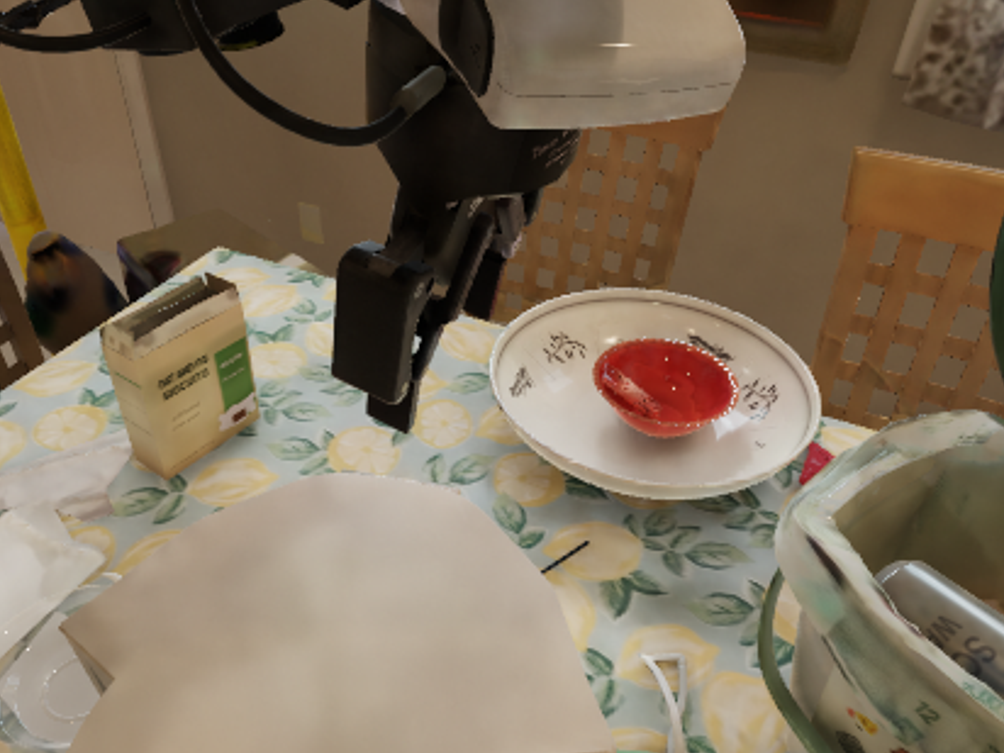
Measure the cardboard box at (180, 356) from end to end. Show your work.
True size ~ 17.0 cm
Edge pixels: (162, 295), (209, 450)
Size in pixels = sqrt((209 - 162)**2 + (450 - 295)**2) = 162 px
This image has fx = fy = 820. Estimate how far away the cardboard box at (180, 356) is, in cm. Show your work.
Depth = focal length * true size / size in pixels = 820 * 17.0 / 162 = 86.0 cm
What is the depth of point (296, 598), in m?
0.337
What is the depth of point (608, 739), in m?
0.307
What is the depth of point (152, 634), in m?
0.331
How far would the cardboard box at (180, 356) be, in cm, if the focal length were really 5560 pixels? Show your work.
Depth = focal length * true size / size in pixels = 5560 * 17.0 / 162 = 583.5 cm
